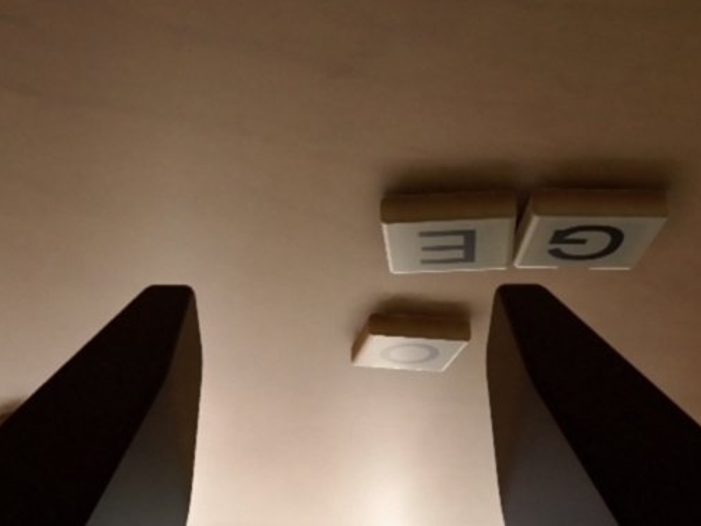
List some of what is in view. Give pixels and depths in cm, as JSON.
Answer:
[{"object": "letter tile", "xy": [429, 337], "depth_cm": 18.4}]

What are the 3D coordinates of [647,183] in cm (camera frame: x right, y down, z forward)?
(4.0, -1.1, 14.1)

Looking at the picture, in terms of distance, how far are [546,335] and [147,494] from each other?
3.2cm

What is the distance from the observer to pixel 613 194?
0.141 m

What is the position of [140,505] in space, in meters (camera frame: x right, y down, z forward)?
(-0.014, 0.017, 0.071)

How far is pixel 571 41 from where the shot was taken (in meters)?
0.112

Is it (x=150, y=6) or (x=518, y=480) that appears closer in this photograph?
(x=518, y=480)

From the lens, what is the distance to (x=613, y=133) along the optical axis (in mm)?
129

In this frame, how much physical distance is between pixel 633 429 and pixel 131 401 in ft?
0.110

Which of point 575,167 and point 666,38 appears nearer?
point 666,38

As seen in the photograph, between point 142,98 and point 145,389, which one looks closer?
point 145,389

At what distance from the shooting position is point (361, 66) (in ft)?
0.380

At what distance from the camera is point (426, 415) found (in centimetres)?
24.3

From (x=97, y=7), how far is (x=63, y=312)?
8.8cm

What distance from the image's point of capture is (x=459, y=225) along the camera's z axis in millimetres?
143

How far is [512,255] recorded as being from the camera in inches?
6.13

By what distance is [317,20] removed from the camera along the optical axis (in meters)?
0.108
